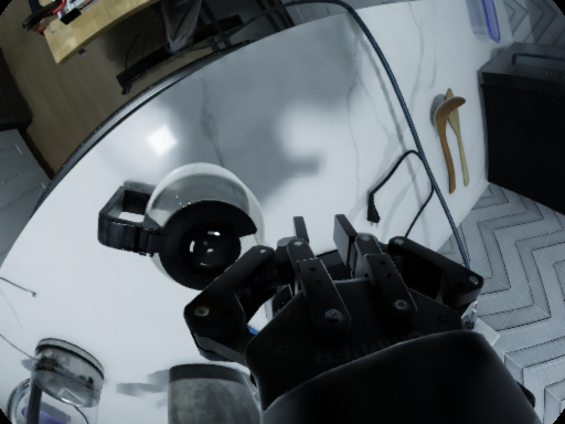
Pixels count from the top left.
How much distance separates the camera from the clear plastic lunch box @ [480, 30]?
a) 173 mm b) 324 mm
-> b
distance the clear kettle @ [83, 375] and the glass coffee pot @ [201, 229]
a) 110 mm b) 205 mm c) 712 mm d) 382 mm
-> d
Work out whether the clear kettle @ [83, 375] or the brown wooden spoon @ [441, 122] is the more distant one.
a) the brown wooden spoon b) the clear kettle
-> a
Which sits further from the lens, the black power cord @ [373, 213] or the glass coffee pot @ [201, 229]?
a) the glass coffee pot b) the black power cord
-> b
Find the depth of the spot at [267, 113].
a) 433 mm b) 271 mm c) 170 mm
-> b
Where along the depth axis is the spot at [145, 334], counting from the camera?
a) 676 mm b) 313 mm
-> b
